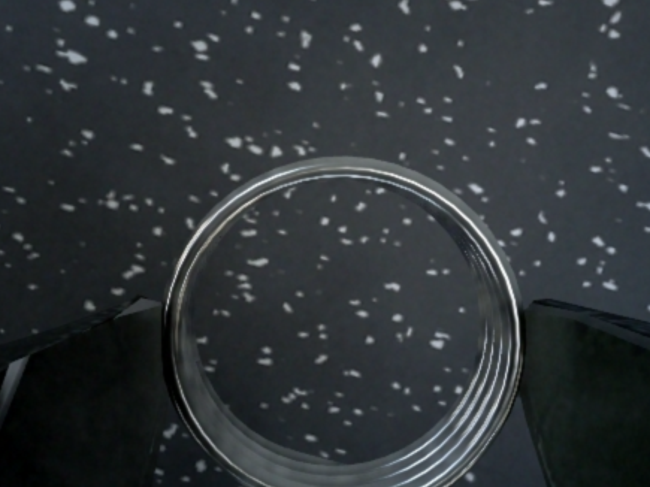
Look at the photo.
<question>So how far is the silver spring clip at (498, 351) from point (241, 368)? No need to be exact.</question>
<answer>About 0.17 m apart.</answer>
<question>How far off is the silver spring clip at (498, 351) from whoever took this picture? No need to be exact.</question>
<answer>The depth is 0.11 m.</answer>
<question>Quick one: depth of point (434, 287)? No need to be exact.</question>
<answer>It's roughly 0.27 m from the lens.</answer>
